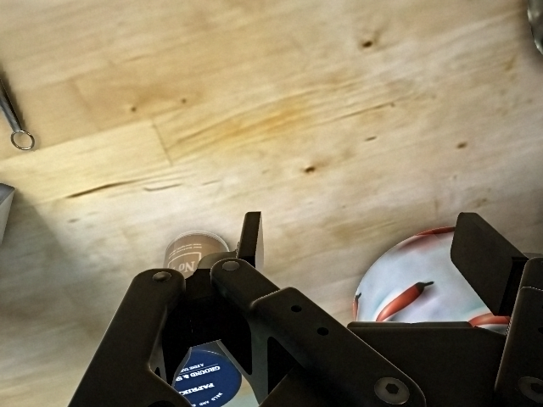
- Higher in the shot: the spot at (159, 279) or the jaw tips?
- The jaw tips are higher in the shot.
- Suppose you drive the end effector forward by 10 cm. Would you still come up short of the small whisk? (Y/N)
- N
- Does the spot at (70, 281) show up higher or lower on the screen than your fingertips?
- In the image, the spot at (70, 281) appears lower than the fingertips.
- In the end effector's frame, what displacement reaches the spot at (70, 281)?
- I'd say 17.9 cm left, 9.1 cm down and 9.0 cm forward.
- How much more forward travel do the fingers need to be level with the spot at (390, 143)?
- Still 11.0 cm.
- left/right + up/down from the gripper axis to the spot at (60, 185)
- Aligning the claw with the spot at (60, 185) in gripper coordinates takes 16.7 cm left and 1.4 cm down.
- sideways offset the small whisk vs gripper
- Something like 17.8 cm left.
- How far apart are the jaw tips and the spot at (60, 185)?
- About 18.7 cm.
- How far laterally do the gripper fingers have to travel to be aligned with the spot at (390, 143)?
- Around 4.3 cm right.
